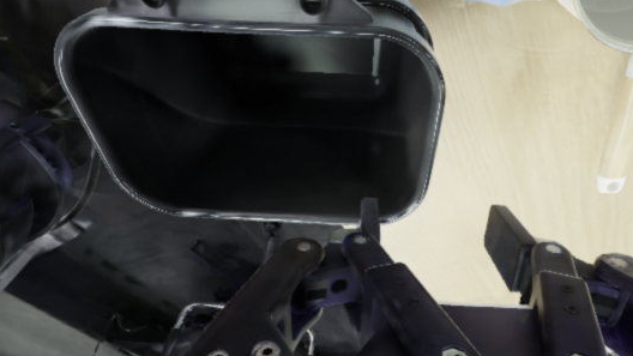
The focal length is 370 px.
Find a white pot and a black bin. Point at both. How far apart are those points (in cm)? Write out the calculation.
White pot: pixel (631, 125), depth ≈ 33.7 cm
Black bin: pixel (236, 89), depth ≈ 34.8 cm
Difference across the image ≈ 36.7 cm
Depth difference = 34.8 - 33.7 = 1.1 cm
Total distance = sqrt(difference across the image^2 + depth difference^2) = sqrt(36.7^2 + 1.1^2) = 36.7 cm
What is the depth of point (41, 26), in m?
1.11
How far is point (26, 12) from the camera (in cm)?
108.8
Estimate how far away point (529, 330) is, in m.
0.09
